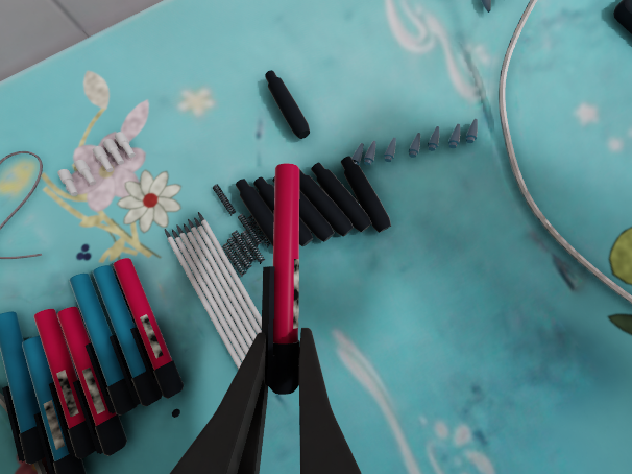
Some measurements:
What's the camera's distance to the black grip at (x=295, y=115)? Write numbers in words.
nineteen centimetres
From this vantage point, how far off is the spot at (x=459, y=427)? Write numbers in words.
seventeen centimetres
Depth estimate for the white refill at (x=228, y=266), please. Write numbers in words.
eighteen centimetres
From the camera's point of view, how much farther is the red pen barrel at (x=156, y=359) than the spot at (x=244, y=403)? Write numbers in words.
nine centimetres
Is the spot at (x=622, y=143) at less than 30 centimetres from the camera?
yes
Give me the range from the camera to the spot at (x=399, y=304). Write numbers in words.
eighteen centimetres
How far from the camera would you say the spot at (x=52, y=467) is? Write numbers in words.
sixteen centimetres
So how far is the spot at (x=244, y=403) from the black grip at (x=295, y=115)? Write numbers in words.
sixteen centimetres
